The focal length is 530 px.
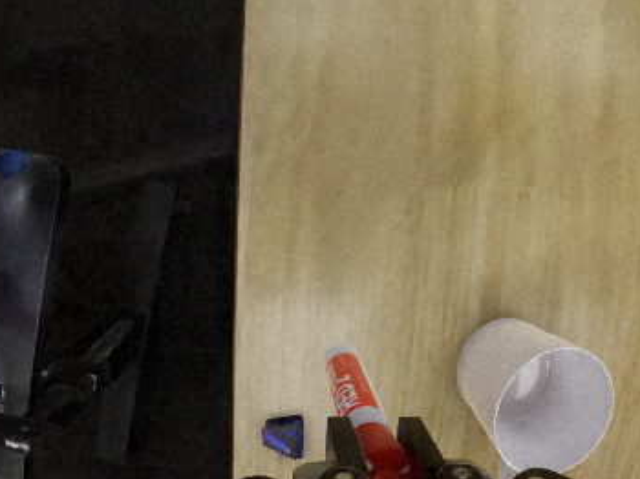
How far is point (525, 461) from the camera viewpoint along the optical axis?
10.26 inches

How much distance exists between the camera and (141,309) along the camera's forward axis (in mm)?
976

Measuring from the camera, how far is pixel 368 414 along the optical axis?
0.542 ft

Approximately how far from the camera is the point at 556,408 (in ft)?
0.972

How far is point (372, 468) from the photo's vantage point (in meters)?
0.137

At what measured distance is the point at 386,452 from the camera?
0.137 m

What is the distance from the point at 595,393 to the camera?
0.866 ft

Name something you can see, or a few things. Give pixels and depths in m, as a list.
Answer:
- black blue wedge (286, 430): 0.313 m
- white cup (518, 406): 0.317 m

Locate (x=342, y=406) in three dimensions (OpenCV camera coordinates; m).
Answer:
(0.009, 0.059, 0.181)

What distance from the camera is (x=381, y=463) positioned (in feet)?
0.449

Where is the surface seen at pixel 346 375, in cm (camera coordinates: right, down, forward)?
(1.1, 5.4, 20.5)
